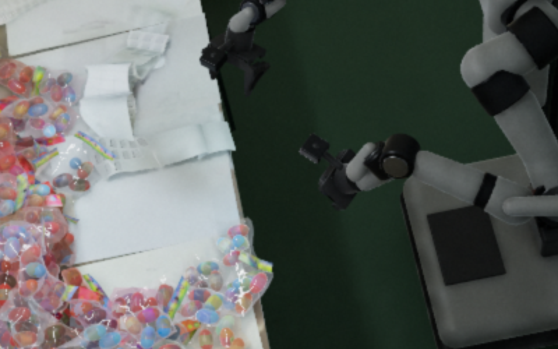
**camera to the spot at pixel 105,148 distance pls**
The spot at pixel 105,148 sits about 2.73 metres away.

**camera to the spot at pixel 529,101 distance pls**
The spot at pixel 529,101 sits about 2.21 metres away.

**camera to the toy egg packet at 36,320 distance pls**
The toy egg packet at 36,320 sits about 2.42 metres away.

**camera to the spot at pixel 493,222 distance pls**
The spot at pixel 493,222 sits about 3.19 metres away.

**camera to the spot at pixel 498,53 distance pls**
The spot at pixel 498,53 sits about 2.20 metres away.

